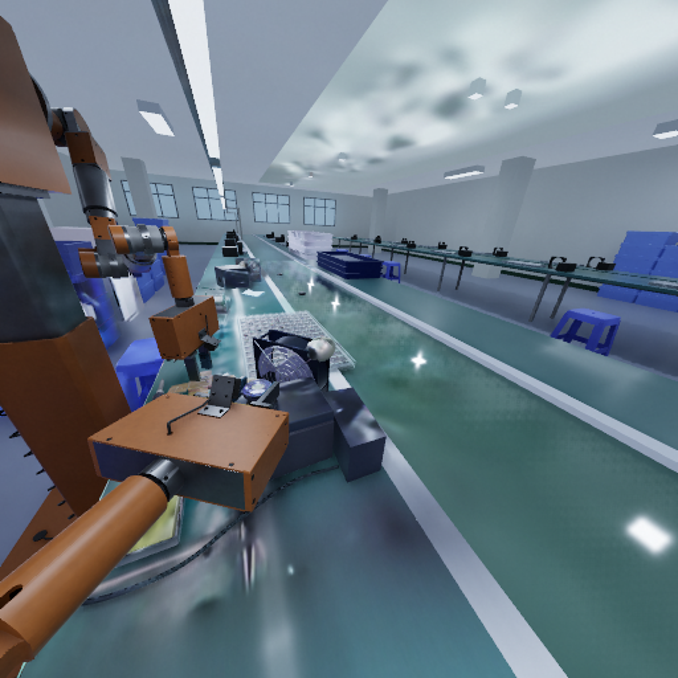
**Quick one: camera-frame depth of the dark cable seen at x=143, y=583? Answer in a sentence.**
I'd say 0.261 m.

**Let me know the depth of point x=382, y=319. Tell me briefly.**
1.129 m.

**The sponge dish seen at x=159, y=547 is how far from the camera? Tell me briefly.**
About 0.288 m.

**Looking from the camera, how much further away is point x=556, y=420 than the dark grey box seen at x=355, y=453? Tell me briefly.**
Something like 0.202 m.

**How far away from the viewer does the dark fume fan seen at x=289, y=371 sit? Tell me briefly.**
About 0.487 m.

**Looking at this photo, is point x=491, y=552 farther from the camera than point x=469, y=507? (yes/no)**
no

